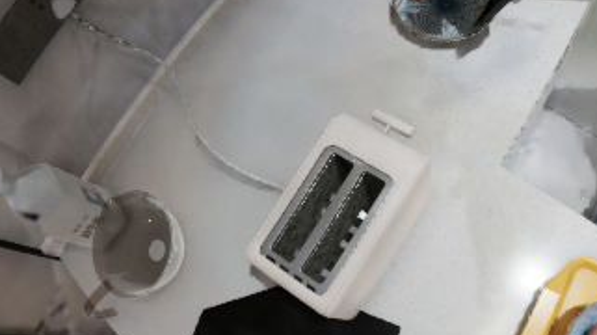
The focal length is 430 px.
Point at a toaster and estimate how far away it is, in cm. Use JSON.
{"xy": [354, 172], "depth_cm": 47.4}
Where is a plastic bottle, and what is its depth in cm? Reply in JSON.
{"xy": [71, 196], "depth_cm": 57.0}
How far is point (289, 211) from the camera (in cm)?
47.4
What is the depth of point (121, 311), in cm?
65.0
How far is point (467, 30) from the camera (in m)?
0.664
